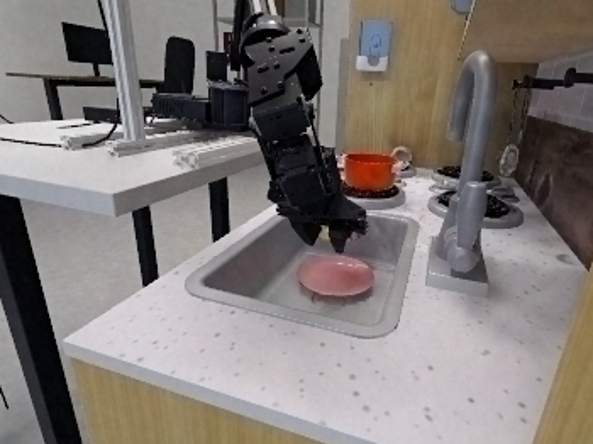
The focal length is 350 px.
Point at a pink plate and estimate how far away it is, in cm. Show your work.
Position in the image: (341, 268)
Opposite edges: (296, 276), (374, 276)
Size in the image = 374 − 296 = 78 px
Real size ≈ 9.8 cm
Depth = focal length × real size ÷ size in the image = 350 × 9.8 ÷ 78 = 44.0 cm
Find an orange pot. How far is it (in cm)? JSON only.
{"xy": [356, 168], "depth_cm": 51.9}
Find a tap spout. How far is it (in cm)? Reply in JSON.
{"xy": [483, 107], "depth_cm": 29.2}
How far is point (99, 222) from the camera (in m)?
1.887
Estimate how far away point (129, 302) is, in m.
0.268
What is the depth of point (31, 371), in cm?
51.8
